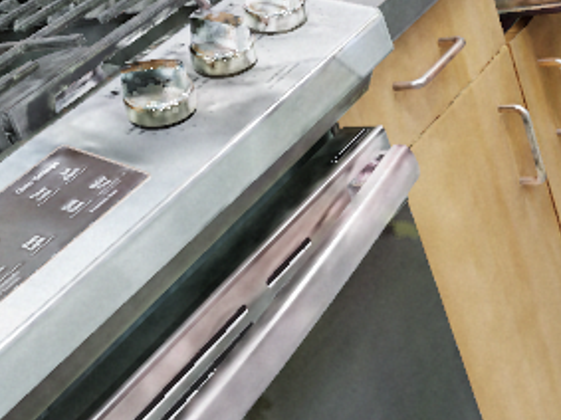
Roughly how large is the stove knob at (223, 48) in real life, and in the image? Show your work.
Physical size ≈ 4.7 cm
Opposite edges: (223, 11), (223, 78)
Apparent size = 78 − 11 = 67 px
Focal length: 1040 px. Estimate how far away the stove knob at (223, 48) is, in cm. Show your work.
Depth = focal length × physical size / apparent size = 1040 × 4.7 / 67 = 73.0 cm
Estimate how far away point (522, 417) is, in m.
1.24
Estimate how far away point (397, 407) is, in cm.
89.7
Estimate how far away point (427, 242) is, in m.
1.07
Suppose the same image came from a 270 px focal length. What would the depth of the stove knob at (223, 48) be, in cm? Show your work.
Depth = focal length × physical size / apparent size = 270 × 4.7 / 67 = 18.9 cm
